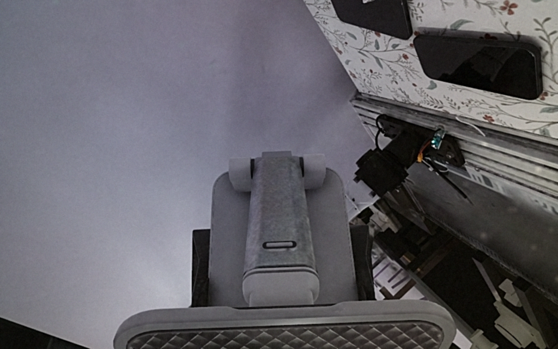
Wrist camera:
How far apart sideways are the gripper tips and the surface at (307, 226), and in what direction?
0.8 cm to the right

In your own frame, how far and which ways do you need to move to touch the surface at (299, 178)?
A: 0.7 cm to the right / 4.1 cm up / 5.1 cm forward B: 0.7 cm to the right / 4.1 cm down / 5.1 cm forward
A: 0.7 cm to the right / 4.1 cm up / 5.1 cm forward

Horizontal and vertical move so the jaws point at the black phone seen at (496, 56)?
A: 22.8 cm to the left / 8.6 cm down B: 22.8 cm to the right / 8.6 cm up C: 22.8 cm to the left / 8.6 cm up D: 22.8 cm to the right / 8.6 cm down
B: 22.8 cm to the right / 8.6 cm up

